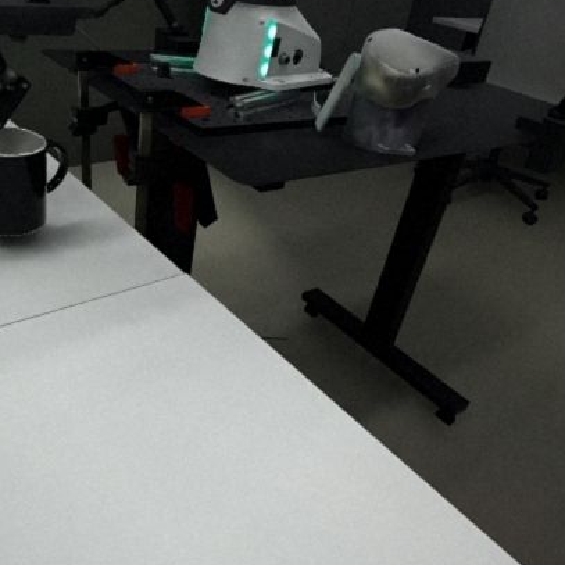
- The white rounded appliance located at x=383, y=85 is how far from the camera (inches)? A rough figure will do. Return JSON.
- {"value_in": 28}
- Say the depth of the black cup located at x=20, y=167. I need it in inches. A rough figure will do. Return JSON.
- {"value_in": 22}
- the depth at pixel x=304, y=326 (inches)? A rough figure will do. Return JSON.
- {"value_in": 72}
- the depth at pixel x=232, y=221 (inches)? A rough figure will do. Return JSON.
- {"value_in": 93}
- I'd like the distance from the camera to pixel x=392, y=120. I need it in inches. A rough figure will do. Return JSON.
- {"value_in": 29}
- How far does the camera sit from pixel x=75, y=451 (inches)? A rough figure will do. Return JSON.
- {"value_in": 16}
